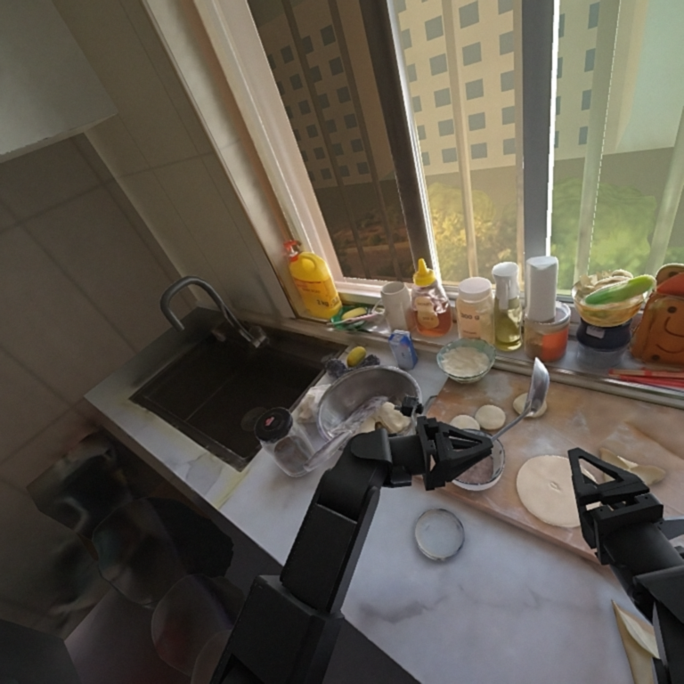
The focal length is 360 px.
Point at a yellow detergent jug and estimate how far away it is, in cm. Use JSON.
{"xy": [313, 275], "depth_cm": 108.7}
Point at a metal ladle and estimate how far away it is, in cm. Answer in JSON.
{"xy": [537, 403], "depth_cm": 56.3}
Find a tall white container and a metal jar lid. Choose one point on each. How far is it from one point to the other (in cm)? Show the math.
Tall white container: pixel (547, 291), depth: about 70.3 cm
Metal jar lid: pixel (433, 530), depth: about 64.0 cm
Difference across the image: about 49.6 cm
Depth difference = 70.3 - 64.0 = 6.3 cm
Distance = sqrt(difference across the image^2 + depth difference^2) = sqrt(49.6^2 + 6.3^2) = 50.0 cm
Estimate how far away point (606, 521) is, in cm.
37.5
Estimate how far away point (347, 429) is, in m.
0.766
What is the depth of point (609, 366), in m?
0.725
